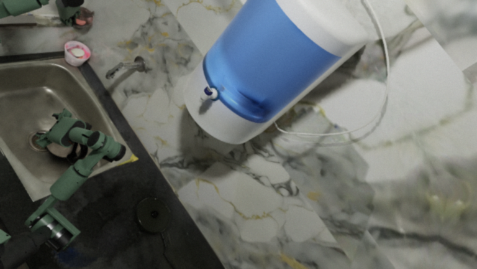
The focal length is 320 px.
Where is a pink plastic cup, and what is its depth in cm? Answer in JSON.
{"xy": [69, 58], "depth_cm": 151.6}
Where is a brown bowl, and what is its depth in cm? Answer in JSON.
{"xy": [85, 14], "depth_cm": 146.1}
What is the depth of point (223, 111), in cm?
92.6
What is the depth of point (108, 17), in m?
1.447
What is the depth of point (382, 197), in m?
0.988
